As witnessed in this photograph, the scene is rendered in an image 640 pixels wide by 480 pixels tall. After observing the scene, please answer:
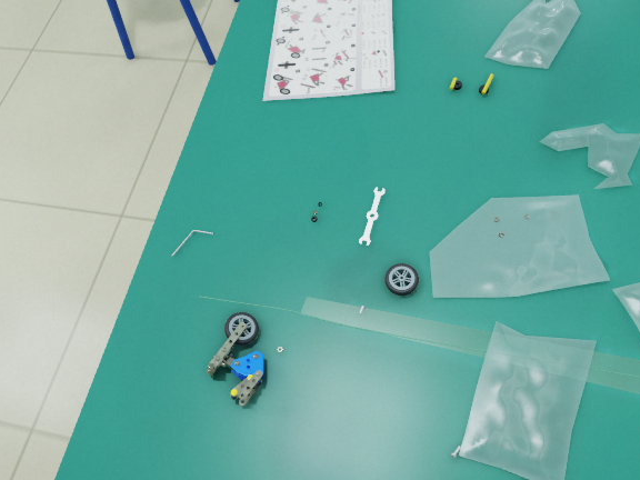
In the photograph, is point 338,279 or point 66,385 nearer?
point 338,279

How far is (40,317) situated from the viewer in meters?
1.451

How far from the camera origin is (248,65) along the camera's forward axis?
0.750 metres

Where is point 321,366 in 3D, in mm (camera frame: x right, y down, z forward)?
(2, 127, 548)

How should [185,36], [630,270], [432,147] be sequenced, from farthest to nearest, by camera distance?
[185,36] > [432,147] > [630,270]

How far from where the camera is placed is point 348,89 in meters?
0.705

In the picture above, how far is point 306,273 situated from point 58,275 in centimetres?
115.2

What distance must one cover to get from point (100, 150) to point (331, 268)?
1331mm

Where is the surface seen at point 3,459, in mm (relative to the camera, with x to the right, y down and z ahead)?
(-750, 521, 1291)

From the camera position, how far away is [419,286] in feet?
1.882

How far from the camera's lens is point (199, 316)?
0.590 metres

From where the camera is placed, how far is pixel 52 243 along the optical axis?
1.553 m

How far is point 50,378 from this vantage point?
1.369 m

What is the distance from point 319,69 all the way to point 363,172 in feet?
0.581

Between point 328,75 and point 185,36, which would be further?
point 185,36

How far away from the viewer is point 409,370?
0.535 metres

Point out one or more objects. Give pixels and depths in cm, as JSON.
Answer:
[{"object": "clear wrapper", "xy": [606, 151], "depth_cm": 61.0}, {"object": "clear plastic bag", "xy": [551, 27], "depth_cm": 69.9}, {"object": "clear plastic sheet", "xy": [533, 247], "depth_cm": 57.1}]

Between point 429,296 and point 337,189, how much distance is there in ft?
0.549
